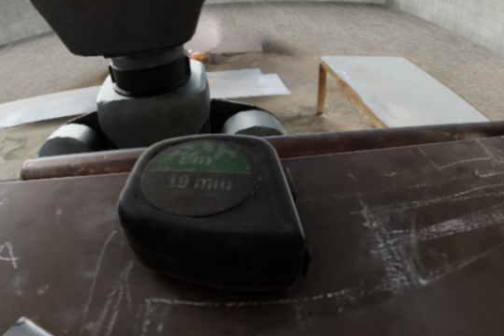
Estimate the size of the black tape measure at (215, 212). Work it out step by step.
True span ≈ 7.0 cm
Edge pixels: (117, 212), (296, 212)
Span in pixels = 296 − 117 = 179 px
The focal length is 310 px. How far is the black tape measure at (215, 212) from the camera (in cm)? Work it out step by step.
Depth = focal length × true span / span in pixels = 310 × 7.0 / 179 = 12.1 cm
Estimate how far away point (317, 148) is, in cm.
21.3
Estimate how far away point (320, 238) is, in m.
0.146
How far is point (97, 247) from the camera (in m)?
0.152
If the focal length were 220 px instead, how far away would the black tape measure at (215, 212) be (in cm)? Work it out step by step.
Depth = focal length × true span / span in pixels = 220 × 7.0 / 179 = 8.6 cm
